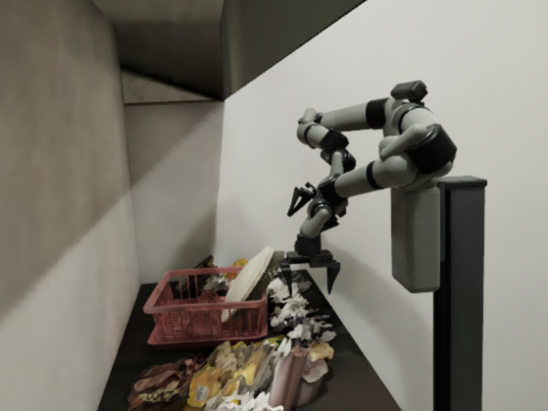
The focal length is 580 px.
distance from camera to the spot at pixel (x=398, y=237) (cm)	157.5
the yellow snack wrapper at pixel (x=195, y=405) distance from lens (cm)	113.7
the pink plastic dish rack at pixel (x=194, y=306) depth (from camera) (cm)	147.0
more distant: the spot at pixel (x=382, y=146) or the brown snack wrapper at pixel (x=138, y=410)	spot at pixel (x=382, y=146)
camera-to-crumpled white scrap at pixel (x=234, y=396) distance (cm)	115.9
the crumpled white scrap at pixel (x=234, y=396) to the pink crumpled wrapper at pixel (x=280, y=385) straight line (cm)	9.4
